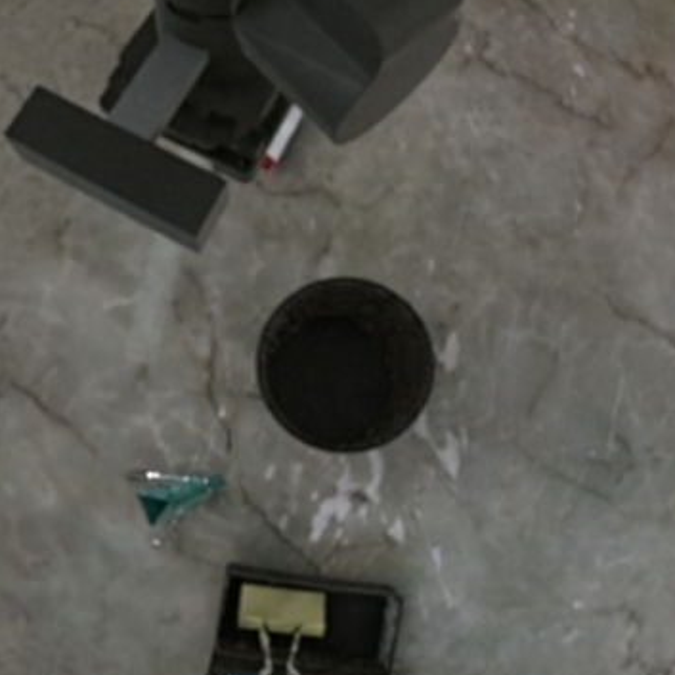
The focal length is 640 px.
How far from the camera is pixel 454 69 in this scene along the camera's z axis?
463 millimetres

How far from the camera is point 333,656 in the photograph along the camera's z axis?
370 millimetres

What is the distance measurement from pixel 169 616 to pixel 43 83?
38.9 centimetres

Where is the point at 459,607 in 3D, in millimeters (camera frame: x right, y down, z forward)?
(77, 180, 393)

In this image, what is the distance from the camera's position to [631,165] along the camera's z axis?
46.6 centimetres

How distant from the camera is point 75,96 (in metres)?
0.42

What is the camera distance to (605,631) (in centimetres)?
39.8

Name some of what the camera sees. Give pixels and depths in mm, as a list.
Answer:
- teal binder clip (163, 505): 359 mm
- black mesh pen cup (316, 383): 407 mm

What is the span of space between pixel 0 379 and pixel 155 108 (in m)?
0.25

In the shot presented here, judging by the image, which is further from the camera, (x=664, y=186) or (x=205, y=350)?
(x=664, y=186)

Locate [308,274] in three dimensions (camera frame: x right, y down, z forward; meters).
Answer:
(-0.019, -0.042, 0.422)

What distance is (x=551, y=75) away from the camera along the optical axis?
0.47 m

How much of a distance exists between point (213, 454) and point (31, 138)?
0.766ft

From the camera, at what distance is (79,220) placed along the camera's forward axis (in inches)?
16.14

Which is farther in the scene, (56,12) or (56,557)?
(56,12)

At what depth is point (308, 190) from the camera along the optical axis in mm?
432

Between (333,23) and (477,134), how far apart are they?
0.32 metres
